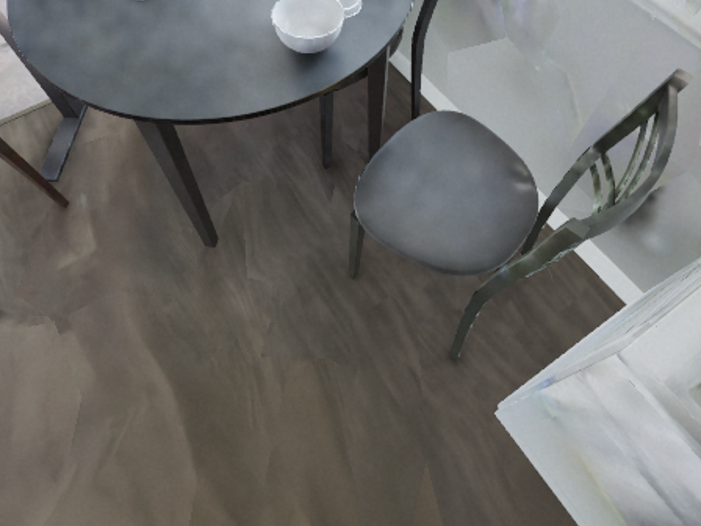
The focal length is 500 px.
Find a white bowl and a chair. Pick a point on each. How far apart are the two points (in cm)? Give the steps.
White bowl: pixel (313, 22), depth ≈ 119.7 cm
Chair: pixel (445, 216), depth ≈ 125.8 cm
Offset in the image plane ≈ 57.2 cm
Depth offset = 125.8 - 119.7 = 6.1 cm
Straight-line distance = sqrt(offset in the image plane^2 + depth offset^2) = sqrt(57.2^2 + 6.1^2) = 57.5 cm
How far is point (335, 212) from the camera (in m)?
1.801
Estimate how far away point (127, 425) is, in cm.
146.0
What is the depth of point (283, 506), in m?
1.354
